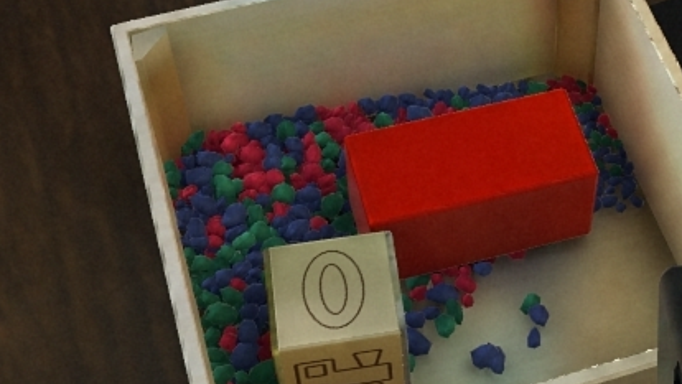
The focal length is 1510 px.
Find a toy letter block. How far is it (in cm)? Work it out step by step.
Location: (320, 361)
Edges: (270, 330), (403, 311)
Size in the image = sqrt((403 - 270)^2 + (330 - 311)^2) = 134 px
True size ≈ 3.1 cm
Distance = focal length * true size / size in the image = 1510 * 3.1 / 134 = 34.9 cm
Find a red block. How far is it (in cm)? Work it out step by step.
Location: (427, 188)
Edges: (352, 212), (592, 159)
Size in the image = sqrt((592 - 352)^2 + (212 - 159)^2) = 246 px
True size ≈ 6.2 cm
Distance = focal length * true size / size in the image = 1510 * 6.2 / 246 = 38.1 cm
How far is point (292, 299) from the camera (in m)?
0.35
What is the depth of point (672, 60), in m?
0.38
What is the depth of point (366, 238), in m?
0.36
